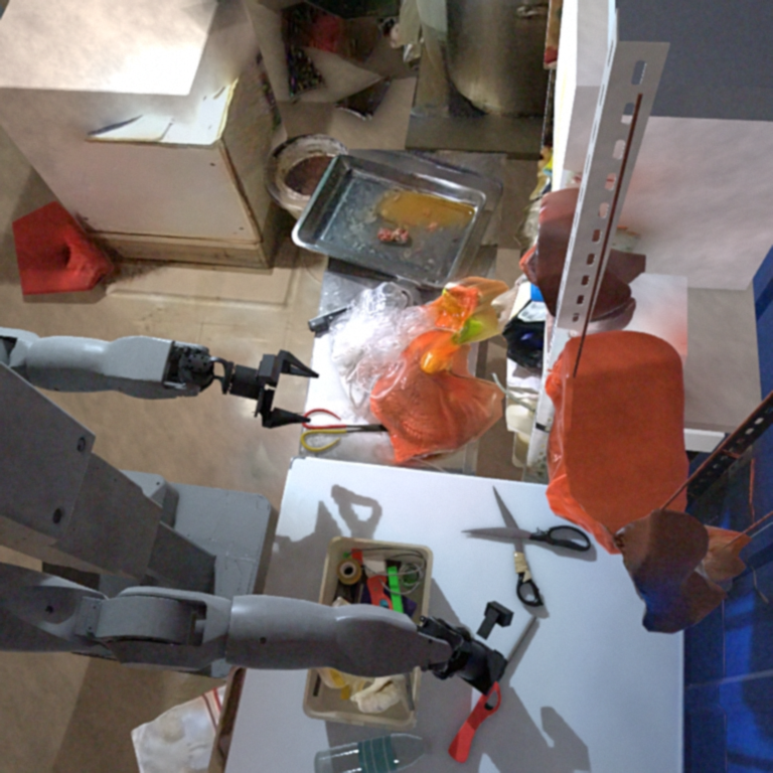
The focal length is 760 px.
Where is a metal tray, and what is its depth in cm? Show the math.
Pixel: (335, 204)
Opposite edges: (311, 195), (469, 242)
Apparent size = √((469 - 311)² + (242 - 195)²) = 165 px
Real size ≈ 40.7 cm
Distance = focal length × real size / apparent size = 760 × 40.7 / 165 = 187.5 cm
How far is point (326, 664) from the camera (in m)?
1.119
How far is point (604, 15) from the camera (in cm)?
98.0
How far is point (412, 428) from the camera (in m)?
1.532
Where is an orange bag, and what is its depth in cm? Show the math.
Pixel: (425, 409)
Opposite edges: (434, 453), (441, 296)
Apparent size = √((441 - 434)² + (453 - 296)²) = 157 px
Real size ≈ 34.5 cm
Distance = focal length × real size / apparent size = 760 × 34.5 / 157 = 167.0 cm
